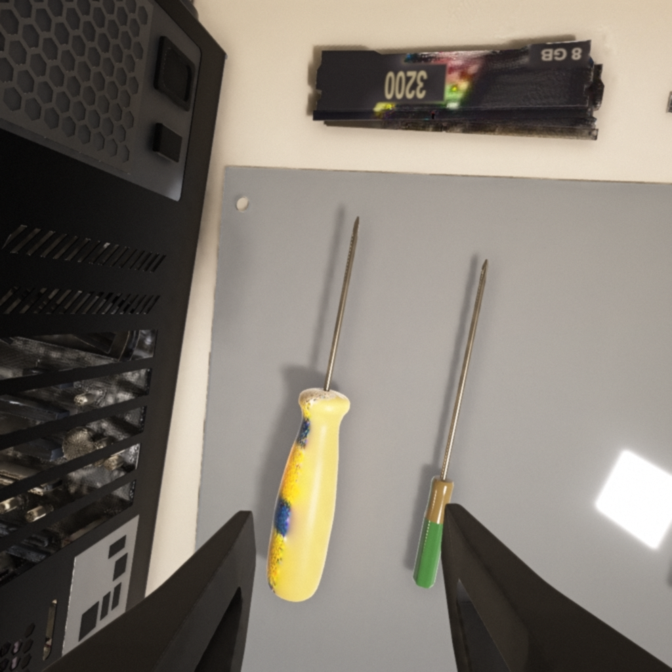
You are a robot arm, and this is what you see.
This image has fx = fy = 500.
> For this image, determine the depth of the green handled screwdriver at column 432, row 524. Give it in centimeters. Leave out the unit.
25.4
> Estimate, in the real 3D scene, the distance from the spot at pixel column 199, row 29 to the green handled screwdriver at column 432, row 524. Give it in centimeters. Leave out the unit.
27.2
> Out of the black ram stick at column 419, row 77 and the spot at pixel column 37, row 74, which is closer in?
spot at pixel column 37, row 74
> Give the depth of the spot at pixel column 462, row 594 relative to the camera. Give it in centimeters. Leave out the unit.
9.3
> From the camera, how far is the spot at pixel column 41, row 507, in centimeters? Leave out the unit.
28.3
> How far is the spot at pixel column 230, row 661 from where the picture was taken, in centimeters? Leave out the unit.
9.0
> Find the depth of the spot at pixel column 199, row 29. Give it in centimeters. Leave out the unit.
24.7
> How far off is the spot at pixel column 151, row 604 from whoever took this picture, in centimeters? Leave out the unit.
7.0
